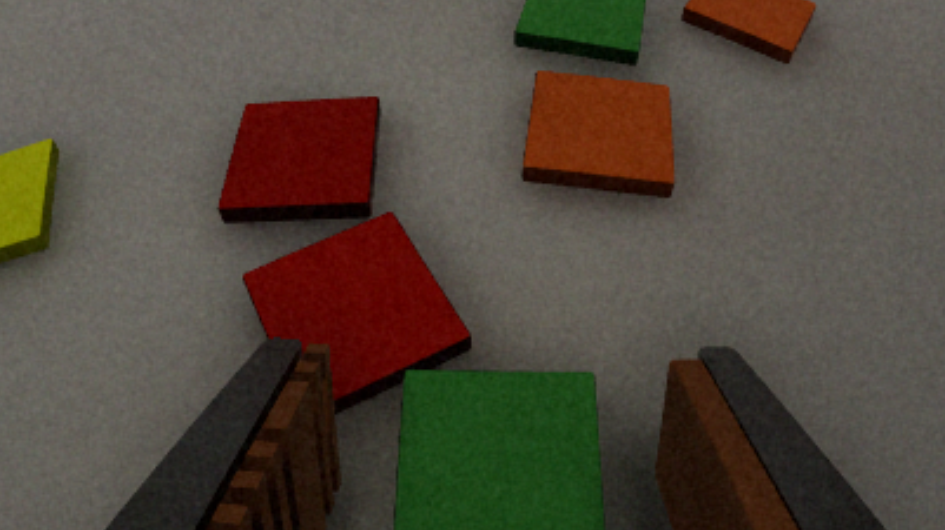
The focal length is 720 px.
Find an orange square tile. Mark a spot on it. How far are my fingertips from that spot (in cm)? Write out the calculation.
Where the fingertips would meet: at (499, 418), depth ≈ 7.1 cm
Orange square tile: at (595, 114), depth ≈ 12.3 cm
Ahead = object depth - fingertip depth = 12.3 - 7.1 = 5.2 cm
Right of the fingertips ≈ 1.5 cm
Down from the fingertips ≈ -4.1 cm
Straight-line distance = √(ahead² + right² + down²) = √(5.2² + 1.5² + (-4.1)²) = 6.8 cm
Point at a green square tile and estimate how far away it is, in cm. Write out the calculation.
Location: (465, 484)
Edges: (395, 469), (600, 469)
Size in the image = 600 - 395 = 205 px
Actual size ≈ 2.5 cm
Distance from the camera = focal length × actual size / size in the image = 720 × 2.5 / 205 = 8.8 cm
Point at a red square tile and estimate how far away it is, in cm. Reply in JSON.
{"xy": [387, 323], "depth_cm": 9.6}
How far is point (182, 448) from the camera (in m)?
0.049
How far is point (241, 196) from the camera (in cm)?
10.8
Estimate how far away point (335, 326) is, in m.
0.095
